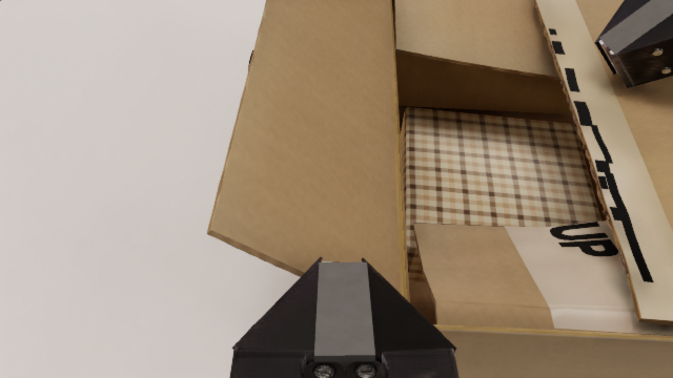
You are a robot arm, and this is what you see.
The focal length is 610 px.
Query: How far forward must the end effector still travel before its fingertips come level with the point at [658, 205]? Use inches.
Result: 2.8 in
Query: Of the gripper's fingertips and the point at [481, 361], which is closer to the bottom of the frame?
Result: the point at [481, 361]
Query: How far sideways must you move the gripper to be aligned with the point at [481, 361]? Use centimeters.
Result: right 4.7 cm
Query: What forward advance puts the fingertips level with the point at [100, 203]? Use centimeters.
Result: 17.6 cm
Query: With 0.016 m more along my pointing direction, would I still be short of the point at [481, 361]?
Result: yes
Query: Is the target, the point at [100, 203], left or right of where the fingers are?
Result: left
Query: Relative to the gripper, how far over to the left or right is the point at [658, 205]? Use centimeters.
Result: right 11.6 cm
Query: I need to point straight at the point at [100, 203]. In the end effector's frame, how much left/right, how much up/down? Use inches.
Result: left 5.2 in, down 2.0 in
